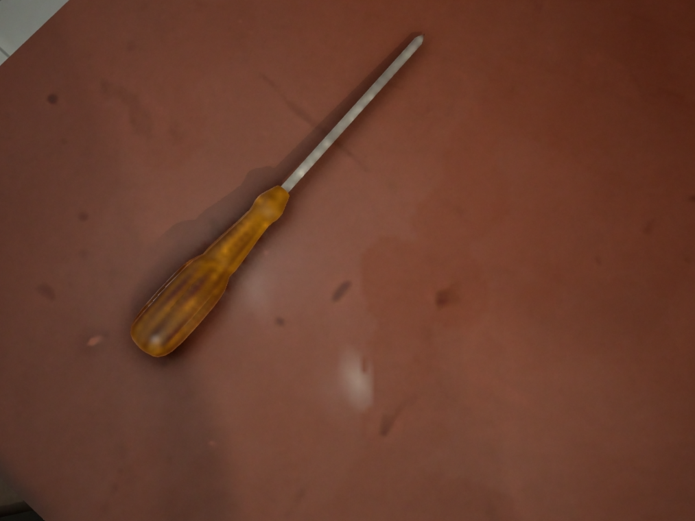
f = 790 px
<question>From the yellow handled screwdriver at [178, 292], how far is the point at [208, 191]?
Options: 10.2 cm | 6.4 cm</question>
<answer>6.4 cm</answer>
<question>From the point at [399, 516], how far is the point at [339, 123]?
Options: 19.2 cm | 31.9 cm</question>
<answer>19.2 cm</answer>
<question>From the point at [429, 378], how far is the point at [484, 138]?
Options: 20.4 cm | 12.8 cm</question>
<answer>12.8 cm</answer>
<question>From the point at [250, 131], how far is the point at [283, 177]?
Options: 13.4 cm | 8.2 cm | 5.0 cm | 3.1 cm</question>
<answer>3.1 cm</answer>
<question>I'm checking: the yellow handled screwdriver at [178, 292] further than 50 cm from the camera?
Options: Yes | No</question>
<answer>No</answer>
